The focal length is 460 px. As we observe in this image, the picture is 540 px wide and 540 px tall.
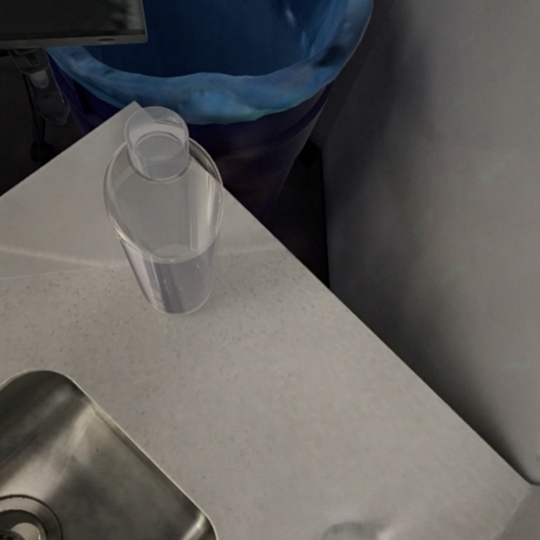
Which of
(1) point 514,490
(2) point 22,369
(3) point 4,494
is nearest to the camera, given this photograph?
(2) point 22,369

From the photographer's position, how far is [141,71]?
1.093 metres

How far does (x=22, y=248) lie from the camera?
0.482 m

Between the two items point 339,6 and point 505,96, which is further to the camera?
point 339,6

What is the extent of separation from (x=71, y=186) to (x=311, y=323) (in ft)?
0.974

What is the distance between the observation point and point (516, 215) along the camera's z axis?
54.5 centimetres

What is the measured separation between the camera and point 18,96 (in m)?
1.464

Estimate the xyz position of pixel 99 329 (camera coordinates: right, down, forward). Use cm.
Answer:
(-17.0, 6.1, 47.0)

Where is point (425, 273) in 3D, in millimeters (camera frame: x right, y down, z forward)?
(259, 8, 759)

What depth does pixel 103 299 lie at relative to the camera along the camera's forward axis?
48.0 cm

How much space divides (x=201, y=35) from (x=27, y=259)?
79.6 centimetres

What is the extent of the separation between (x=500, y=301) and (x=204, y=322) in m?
0.365

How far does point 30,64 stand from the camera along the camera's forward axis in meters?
0.349

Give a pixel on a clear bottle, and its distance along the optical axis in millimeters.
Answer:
(148, 229), 262 millimeters

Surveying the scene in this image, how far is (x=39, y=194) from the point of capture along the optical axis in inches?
19.71

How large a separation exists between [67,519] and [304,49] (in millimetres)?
847

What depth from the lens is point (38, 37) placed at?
0.992 ft
